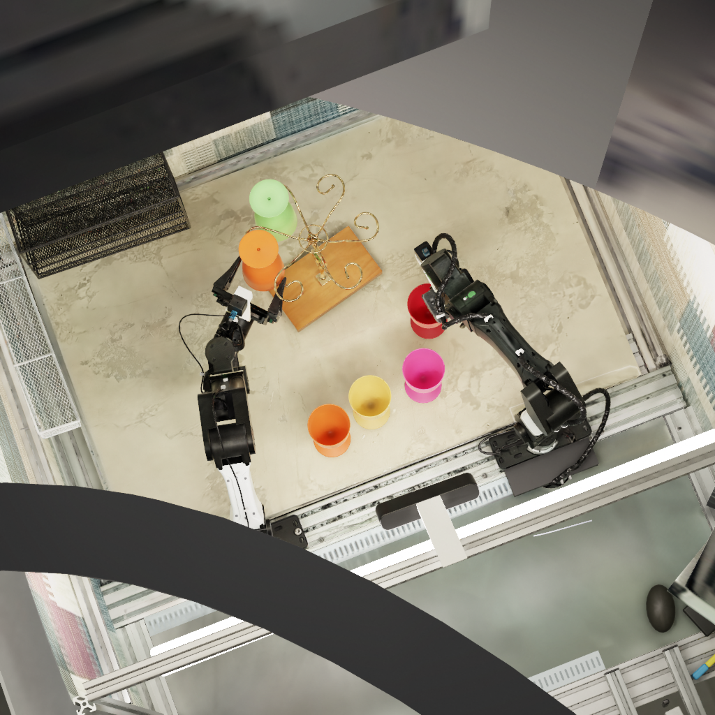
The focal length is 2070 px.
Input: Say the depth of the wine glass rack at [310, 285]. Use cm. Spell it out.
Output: Four hundred twenty-three centimetres
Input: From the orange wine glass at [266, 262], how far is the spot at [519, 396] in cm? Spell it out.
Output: Sixty-three centimetres
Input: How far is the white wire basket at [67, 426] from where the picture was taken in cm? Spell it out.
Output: Three hundred eighty-two centimetres
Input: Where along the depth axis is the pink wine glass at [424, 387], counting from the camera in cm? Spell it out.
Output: Four hundred thirteen centimetres
